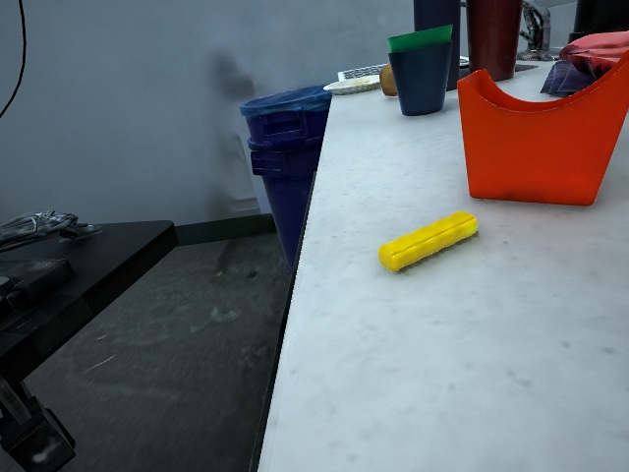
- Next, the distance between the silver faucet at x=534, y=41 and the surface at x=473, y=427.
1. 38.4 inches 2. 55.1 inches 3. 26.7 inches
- 1. 38.4 inches
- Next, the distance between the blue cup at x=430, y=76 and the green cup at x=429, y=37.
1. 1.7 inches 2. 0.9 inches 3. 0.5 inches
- 1. 1.7 inches
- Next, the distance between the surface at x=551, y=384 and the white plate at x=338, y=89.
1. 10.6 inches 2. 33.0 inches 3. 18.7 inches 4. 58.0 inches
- 2. 33.0 inches
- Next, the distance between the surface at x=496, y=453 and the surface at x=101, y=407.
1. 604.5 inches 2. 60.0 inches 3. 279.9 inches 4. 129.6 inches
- 2. 60.0 inches
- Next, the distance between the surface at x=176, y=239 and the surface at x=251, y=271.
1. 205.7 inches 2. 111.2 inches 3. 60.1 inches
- 3. 60.1 inches
